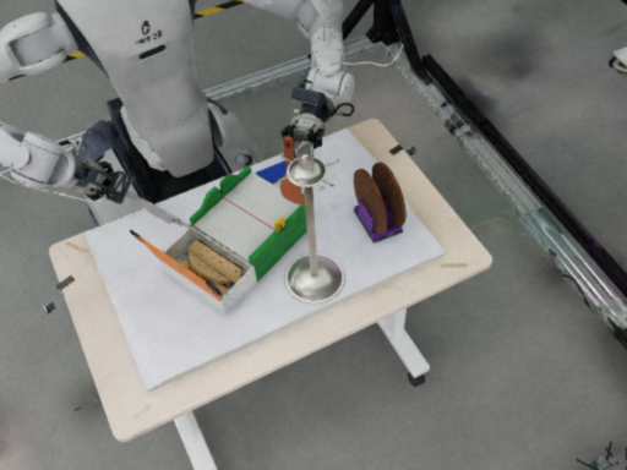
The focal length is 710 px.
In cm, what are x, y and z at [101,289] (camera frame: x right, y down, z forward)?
(-53.3, 13.7, 178.7)

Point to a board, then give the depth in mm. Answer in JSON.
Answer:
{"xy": [263, 230], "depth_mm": 1755}

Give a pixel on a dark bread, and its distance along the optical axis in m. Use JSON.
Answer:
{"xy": [361, 182], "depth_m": 1.772}

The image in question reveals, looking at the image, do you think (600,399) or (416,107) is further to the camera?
(416,107)

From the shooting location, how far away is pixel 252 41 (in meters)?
3.357

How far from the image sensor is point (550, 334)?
7.743ft

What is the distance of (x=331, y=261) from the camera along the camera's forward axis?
1.781 meters

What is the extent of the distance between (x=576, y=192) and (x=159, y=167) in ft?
5.212

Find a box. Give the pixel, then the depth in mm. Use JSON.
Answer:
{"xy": [198, 287], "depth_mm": 1690}

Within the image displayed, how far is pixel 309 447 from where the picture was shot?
2162mm

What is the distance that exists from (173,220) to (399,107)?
1.713 metres

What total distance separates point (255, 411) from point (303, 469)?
0.782 feet

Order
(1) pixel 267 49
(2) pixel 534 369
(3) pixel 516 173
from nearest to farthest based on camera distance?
1. (2) pixel 534 369
2. (3) pixel 516 173
3. (1) pixel 267 49

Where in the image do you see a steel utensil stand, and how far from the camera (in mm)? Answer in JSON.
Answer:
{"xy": [300, 274], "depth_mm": 1750}

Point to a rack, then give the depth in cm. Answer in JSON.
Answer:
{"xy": [363, 218], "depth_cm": 184.3}

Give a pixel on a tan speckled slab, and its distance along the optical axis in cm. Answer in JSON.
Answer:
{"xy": [198, 245], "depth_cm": 178.1}

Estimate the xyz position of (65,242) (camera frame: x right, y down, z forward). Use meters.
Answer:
(-0.654, 0.021, 1.879)

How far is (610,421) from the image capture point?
7.129ft

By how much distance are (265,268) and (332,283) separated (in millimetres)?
170

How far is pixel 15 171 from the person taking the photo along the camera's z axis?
145.8 centimetres

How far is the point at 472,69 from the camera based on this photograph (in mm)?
3175

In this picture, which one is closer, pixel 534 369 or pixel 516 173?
pixel 534 369

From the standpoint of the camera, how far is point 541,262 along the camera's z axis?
8.317 feet
